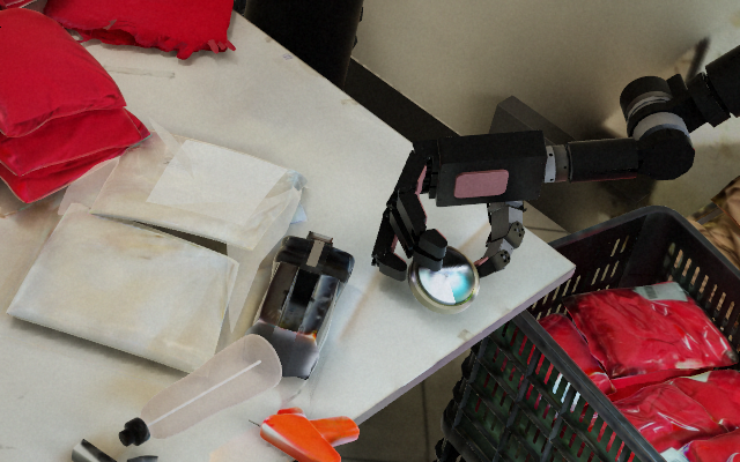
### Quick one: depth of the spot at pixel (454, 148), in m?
2.40 m

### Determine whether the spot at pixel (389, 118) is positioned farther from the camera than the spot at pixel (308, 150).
yes

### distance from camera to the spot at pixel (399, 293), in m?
2.45 m

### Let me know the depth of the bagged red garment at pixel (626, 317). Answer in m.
2.94 m

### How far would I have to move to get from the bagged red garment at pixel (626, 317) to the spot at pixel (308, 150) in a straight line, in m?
0.61 m

